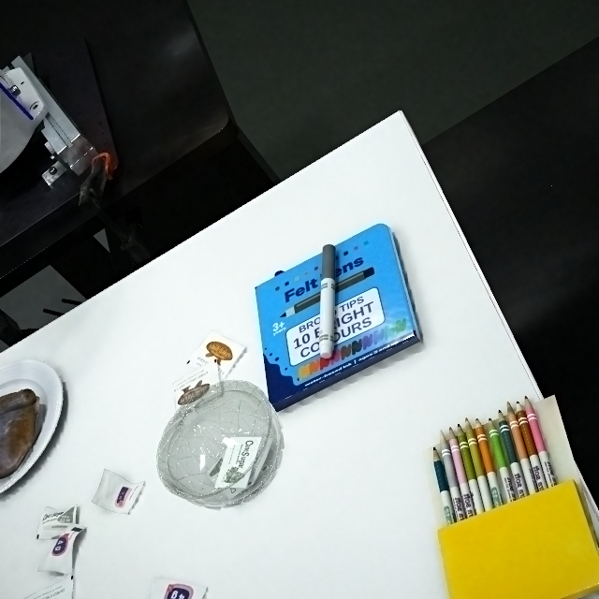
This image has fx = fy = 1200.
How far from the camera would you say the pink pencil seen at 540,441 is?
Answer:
about 0.983 m
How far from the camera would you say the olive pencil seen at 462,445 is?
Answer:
about 1.019 m
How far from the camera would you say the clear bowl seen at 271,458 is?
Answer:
about 1.081 m
